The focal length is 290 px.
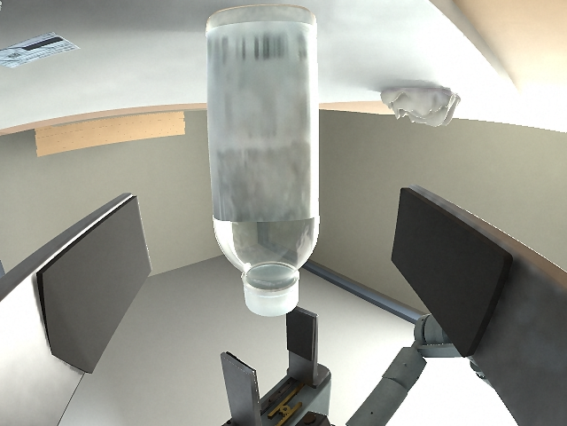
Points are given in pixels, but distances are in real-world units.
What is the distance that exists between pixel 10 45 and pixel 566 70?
0.451 metres

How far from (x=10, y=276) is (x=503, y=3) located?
0.766 feet

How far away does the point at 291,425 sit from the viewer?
8.55 inches

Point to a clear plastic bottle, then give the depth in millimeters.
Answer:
(260,43), 121 millimeters

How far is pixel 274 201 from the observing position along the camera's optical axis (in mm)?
146

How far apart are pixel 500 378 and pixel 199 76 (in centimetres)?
36.6

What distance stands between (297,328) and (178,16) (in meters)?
0.245

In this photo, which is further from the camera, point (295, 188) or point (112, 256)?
point (295, 188)

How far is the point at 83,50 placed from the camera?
0.138 meters

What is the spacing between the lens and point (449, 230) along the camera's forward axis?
2.51 inches

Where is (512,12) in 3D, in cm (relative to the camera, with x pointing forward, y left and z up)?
(10.6, -14.2, 12.4)

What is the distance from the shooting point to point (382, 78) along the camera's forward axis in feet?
1.102

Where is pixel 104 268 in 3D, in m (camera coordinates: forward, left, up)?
(0.064, 0.046, -0.014)

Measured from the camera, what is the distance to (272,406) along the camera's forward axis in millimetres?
237

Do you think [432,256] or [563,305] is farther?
[432,256]

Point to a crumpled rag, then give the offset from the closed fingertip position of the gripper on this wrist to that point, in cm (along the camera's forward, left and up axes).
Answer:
[416, 106], offset (30.0, -21.2, 17.3)

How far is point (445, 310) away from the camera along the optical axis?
2.52 inches

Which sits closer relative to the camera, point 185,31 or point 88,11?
point 88,11

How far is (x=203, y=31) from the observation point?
15.3 cm
